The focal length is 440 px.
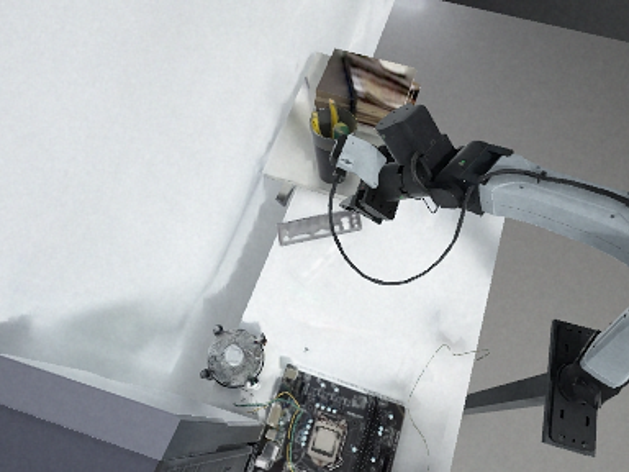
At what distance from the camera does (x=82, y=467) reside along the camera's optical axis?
0.338 m

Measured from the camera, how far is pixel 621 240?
403mm

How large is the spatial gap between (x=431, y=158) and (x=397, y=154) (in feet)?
0.154

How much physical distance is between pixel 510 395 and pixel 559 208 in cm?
65.8

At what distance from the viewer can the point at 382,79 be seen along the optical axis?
89.6cm

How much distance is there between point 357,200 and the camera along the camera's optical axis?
0.666 meters

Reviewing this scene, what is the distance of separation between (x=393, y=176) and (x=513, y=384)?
610mm

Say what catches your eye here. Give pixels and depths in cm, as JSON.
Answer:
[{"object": "silver cpu cooler", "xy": [236, 344], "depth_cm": 74.7}, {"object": "metal port shield plate", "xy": [308, 225], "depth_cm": 87.4}]

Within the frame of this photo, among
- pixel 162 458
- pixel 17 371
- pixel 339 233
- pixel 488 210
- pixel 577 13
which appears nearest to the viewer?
pixel 162 458

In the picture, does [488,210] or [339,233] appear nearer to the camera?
[488,210]

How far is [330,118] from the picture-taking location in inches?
31.21

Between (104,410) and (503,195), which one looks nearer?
(104,410)

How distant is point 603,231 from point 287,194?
57.9 cm

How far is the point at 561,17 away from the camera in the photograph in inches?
79.40

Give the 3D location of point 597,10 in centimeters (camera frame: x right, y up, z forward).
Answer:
(126.8, 101.1, 193.3)

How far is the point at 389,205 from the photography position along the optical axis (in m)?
0.675

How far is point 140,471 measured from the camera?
0.336 metres

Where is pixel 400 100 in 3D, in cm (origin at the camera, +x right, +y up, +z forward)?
(17.1, 26.8, 87.1)
